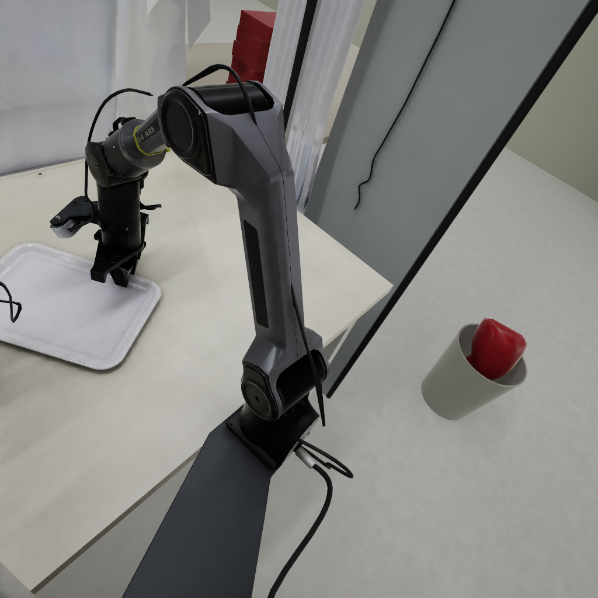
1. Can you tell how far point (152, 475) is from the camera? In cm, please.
52.8
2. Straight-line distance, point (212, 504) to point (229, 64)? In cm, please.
153.4
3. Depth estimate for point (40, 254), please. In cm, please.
70.3
